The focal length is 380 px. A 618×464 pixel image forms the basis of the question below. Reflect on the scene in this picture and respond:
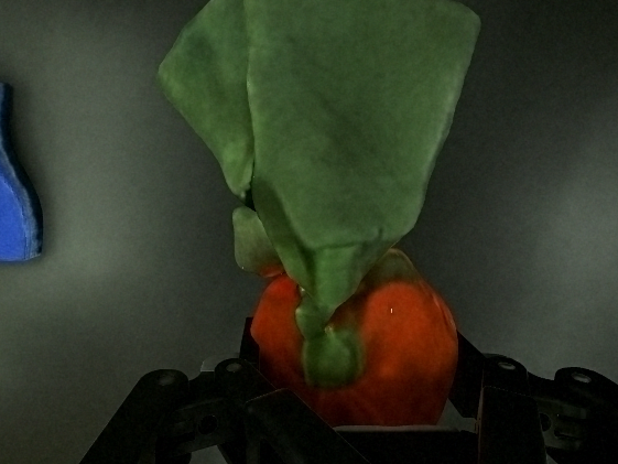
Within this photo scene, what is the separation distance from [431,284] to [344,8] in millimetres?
163

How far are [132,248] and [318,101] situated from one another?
18.9cm

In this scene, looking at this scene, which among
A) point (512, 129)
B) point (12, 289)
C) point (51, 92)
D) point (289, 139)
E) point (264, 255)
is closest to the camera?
point (289, 139)

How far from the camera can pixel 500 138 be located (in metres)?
0.203

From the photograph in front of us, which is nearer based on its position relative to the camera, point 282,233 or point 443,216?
point 282,233

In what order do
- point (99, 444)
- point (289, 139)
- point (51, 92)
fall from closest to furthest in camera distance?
1. point (99, 444)
2. point (289, 139)
3. point (51, 92)

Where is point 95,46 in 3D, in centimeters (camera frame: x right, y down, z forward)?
(-12.4, -10.7, 21.8)

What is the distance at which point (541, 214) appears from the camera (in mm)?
208

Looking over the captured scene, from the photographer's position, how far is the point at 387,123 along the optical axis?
0.106 meters

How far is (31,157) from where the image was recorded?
0.778 ft

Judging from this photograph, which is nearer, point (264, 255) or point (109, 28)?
point (264, 255)

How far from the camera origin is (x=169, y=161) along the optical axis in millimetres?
227

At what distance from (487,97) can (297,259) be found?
15.3 centimetres

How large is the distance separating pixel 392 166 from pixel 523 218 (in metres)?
0.137

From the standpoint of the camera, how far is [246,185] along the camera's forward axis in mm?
126

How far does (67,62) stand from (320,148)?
0.206 m

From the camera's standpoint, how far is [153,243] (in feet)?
0.784

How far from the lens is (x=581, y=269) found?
211 millimetres

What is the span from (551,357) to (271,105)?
22.0cm

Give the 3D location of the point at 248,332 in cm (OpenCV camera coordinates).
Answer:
(-2.3, 3.7, 13.8)

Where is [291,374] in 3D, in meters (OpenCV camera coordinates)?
(-0.006, 0.044, 0.116)

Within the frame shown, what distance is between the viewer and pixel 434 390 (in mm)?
118

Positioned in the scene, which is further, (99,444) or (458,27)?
(458,27)
